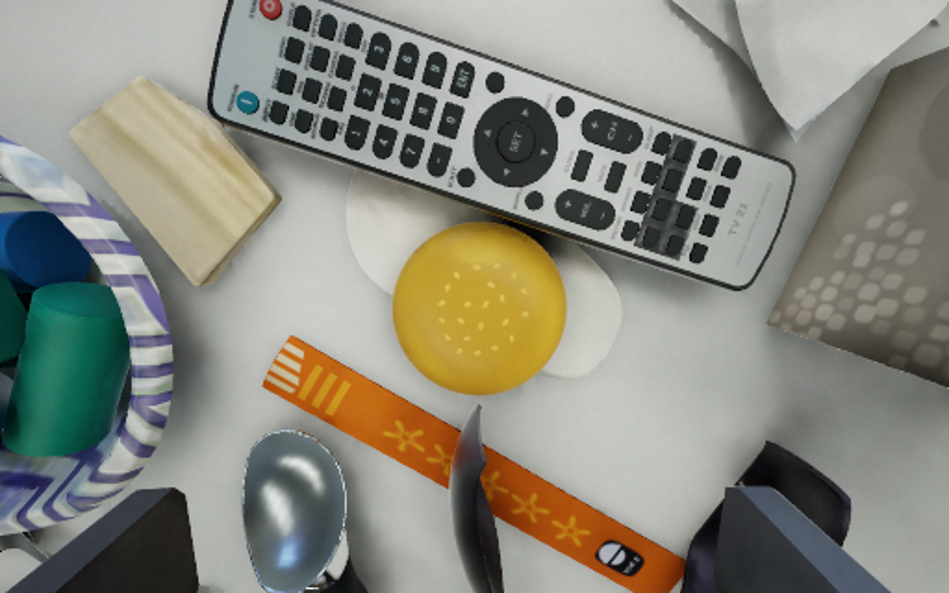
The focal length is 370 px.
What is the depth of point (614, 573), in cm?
18.1
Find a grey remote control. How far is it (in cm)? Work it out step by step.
Position in the image: (707, 197)
Endpoints: (217, 43), (780, 228)
Size in pixels = sqrt((780 - 217)^2 + (228 - 43)^2) = 593 px
Physical size ≈ 20.4 cm
Distance = focal length * physical size / size in pixels = 370 * 20.4 / 593 = 12.7 cm
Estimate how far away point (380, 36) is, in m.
0.122
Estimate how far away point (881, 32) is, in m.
0.129
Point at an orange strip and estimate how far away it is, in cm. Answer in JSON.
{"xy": [388, 425], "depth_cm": 16.6}
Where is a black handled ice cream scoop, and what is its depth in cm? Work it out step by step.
Position in the image: (317, 555)
Endpoints: (242, 527), (346, 506)
Size in pixels = sqrt((346 - 242)^2 + (527 - 506)^2) = 106 px
Physical size ≈ 4.4 cm
Distance = focal length * physical size / size in pixels = 370 * 4.4 / 106 = 15.4 cm
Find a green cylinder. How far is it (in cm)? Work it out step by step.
Position in the image: (47, 421)
Endpoints: (53, 455), (91, 283)
Size in pixels = sqrt((91 - 53)^2 + (455 - 283)^2) = 176 px
Physical size ≈ 6.5 cm
Distance = focal length * physical size / size in pixels = 370 * 6.5 / 176 = 13.7 cm
